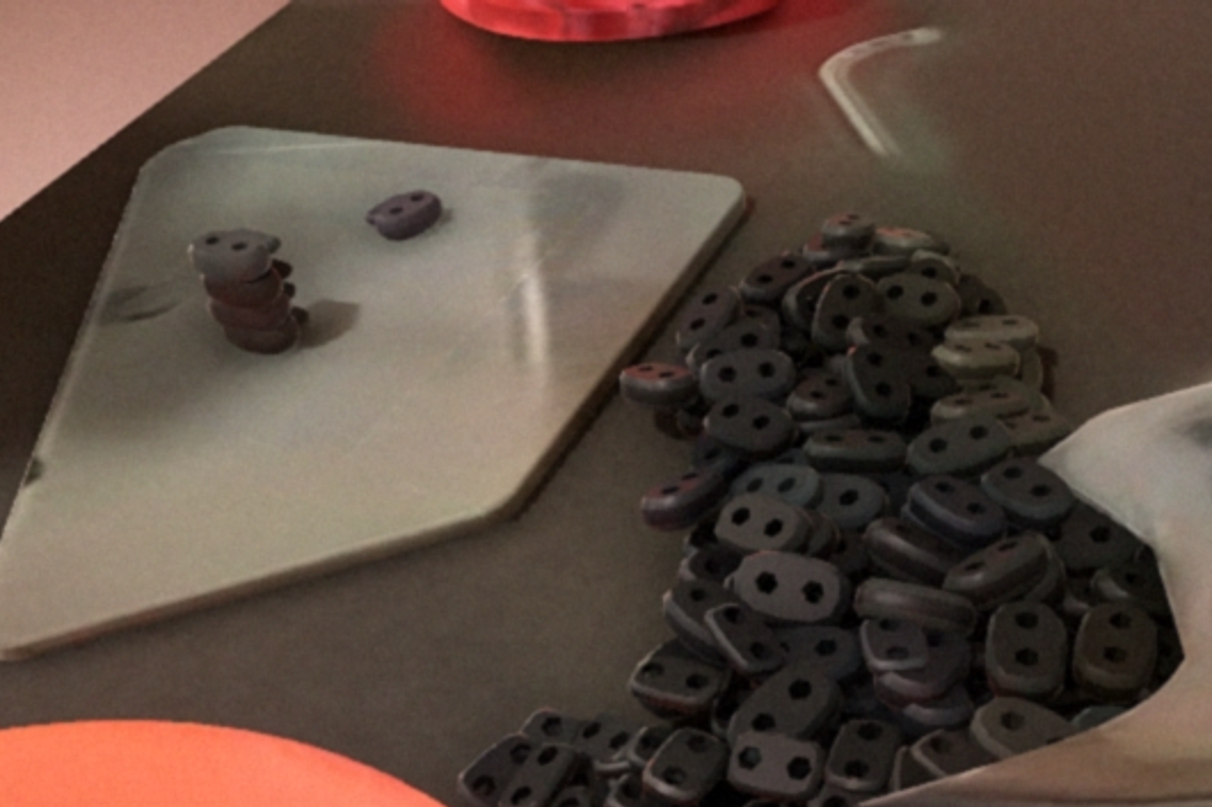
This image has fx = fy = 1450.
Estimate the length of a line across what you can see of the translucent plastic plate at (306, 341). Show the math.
Actual span ≈ 19.4 cm
Edge pixels: (48, 415), (738, 220)
Apparent span = √((738 - 48)² + (415 - 220)²) = 717 px
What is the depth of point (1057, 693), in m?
0.250
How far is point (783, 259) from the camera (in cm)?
37.0
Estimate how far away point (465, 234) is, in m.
0.423
